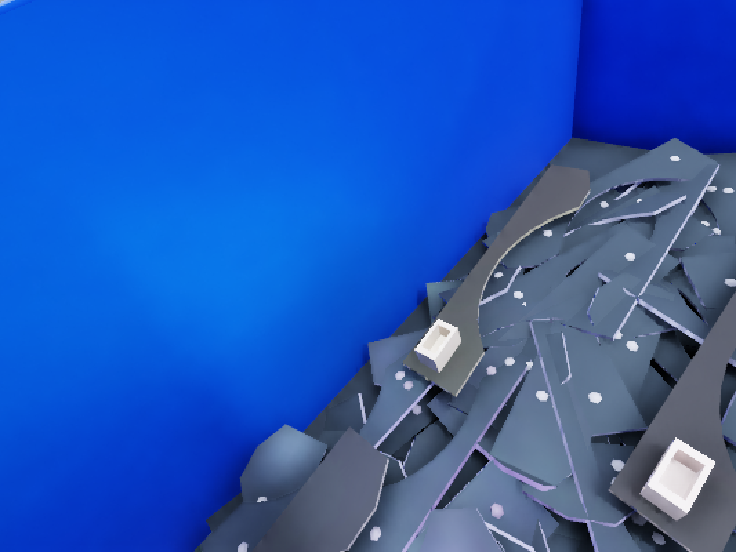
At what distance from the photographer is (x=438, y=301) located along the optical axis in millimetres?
77

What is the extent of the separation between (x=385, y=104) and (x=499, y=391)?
48mm

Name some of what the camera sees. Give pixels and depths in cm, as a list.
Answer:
- flat gray-brown strip [327,522]: 5.1 cm

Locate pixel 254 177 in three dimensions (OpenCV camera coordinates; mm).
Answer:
(-14, -12, 48)

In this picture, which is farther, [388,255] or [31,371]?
[388,255]

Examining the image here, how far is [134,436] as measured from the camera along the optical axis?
0.167ft

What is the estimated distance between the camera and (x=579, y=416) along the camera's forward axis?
53 mm

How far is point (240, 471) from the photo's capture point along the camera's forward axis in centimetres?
6.7

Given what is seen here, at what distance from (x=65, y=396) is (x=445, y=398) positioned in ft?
0.166

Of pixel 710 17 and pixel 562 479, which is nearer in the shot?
pixel 562 479

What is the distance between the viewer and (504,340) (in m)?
0.065

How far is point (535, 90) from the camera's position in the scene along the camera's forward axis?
0.273 feet

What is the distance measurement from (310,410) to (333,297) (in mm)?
24

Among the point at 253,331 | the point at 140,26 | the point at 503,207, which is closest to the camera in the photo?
the point at 140,26

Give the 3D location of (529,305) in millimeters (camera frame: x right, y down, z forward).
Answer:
(29, 5, 67)

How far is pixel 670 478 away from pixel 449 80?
6.4 cm

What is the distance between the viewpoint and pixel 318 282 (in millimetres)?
62

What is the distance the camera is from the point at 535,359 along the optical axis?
61mm
